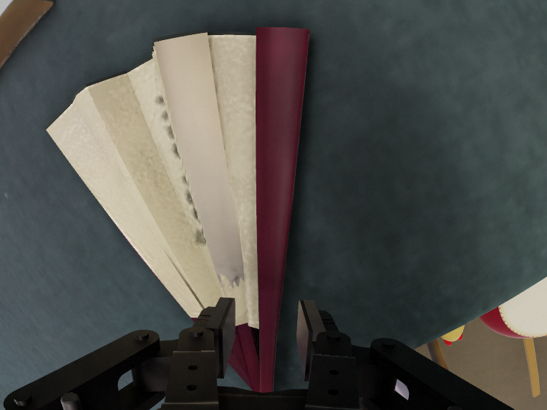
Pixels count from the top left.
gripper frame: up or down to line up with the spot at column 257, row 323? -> In the end effector's frame, the vertical direction toward the spot at column 257, row 323 is down.
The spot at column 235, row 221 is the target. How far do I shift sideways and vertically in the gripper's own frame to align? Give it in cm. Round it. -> The gripper should go 2 centimetres to the left and 4 centimetres up.
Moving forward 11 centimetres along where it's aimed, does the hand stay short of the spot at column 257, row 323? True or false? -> False
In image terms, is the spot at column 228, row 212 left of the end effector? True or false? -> True
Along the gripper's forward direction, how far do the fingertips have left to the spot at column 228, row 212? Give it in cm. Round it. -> 6 centimetres forward.
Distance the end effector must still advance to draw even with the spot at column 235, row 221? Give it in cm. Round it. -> About 6 centimetres along the axis.
